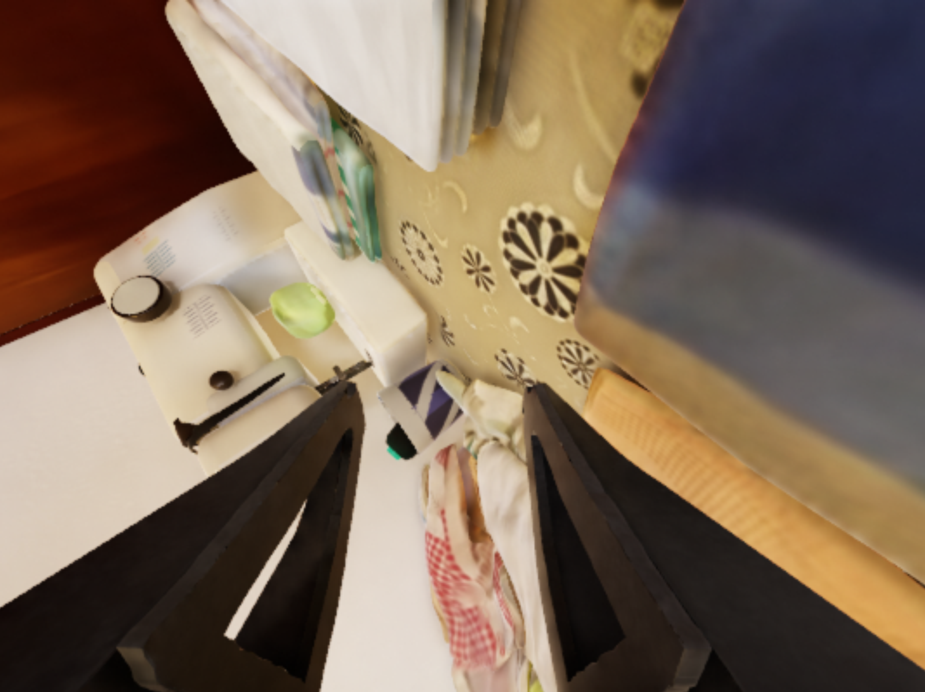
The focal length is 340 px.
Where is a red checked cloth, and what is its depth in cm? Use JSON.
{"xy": [460, 566], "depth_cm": 39.1}
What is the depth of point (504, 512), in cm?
31.3
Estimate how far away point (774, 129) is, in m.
0.065
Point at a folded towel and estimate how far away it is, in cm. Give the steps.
Location: (243, 91)
Opposite edges: (166, 18), (347, 222)
Apparent size = √((347 − 166)² + (222 − 18)²) = 273 px
Actual size ≈ 25.2 cm
Distance from the camera = focal length × actual size ÷ apparent size = 340 × 25.2 ÷ 273 = 31.4 cm
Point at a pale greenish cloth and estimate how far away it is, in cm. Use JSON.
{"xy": [485, 410], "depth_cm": 33.5}
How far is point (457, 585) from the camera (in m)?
0.396
